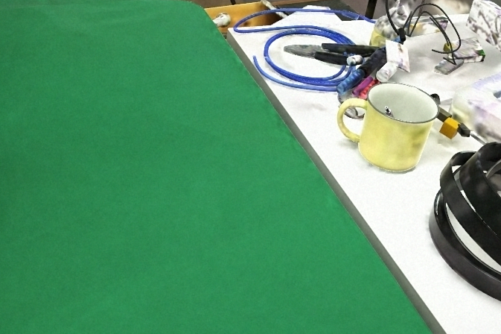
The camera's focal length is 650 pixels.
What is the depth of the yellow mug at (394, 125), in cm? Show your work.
Physical size: about 11.9 cm
Edge pixels: (341, 104), (426, 139)
Size in the image = sqrt((426 - 341)^2 + (139 - 104)^2) = 92 px
Distance = focal length * physical size / size in the image = 650 * 11.9 / 92 = 84.1 cm
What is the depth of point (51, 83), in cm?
86.6
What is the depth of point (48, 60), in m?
0.897
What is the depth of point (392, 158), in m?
0.845
